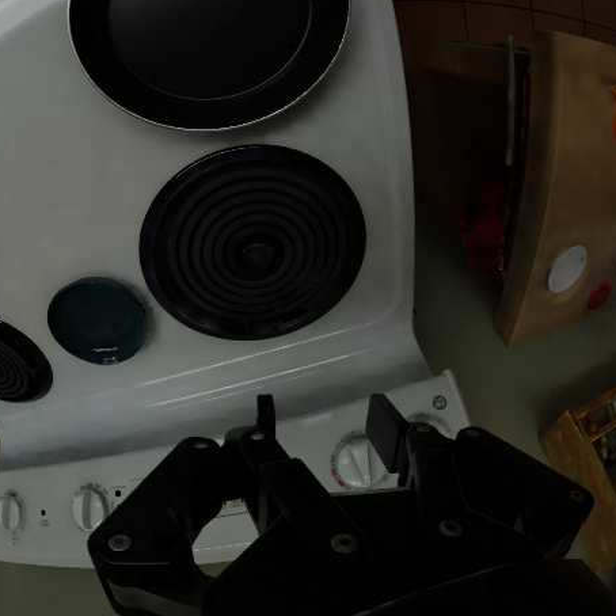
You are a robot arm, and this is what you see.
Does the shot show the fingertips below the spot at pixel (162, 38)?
yes
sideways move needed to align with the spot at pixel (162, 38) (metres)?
0.103 metres to the left
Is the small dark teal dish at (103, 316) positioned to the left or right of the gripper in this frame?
left
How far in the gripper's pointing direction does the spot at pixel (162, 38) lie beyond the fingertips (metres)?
0.108 metres
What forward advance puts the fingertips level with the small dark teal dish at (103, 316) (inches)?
10.0 inches
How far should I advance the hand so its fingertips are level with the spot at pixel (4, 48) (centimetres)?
9.3 centimetres
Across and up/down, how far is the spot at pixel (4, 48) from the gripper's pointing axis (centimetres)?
24.9 centimetres to the left, 27.3 centimetres up
